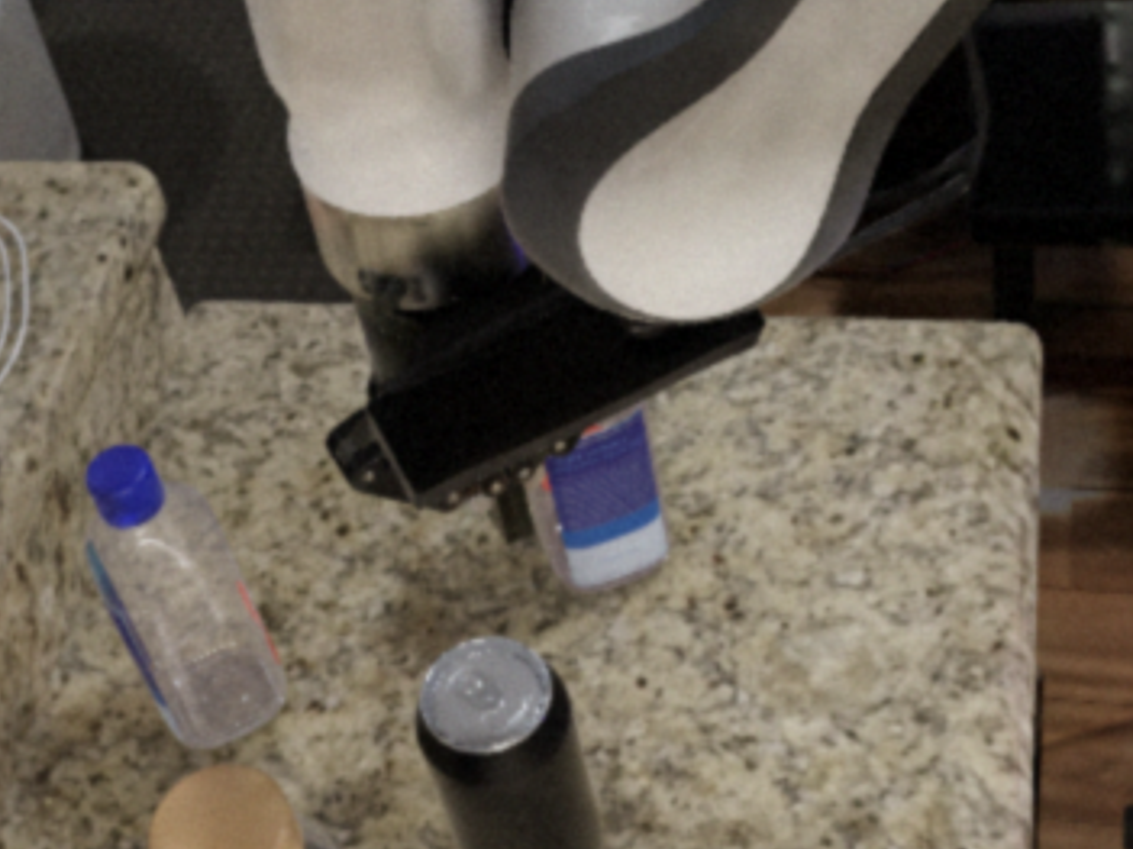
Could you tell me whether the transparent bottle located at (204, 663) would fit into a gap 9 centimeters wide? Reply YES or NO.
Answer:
YES.
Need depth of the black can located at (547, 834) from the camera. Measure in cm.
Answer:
~83.5 centimeters.
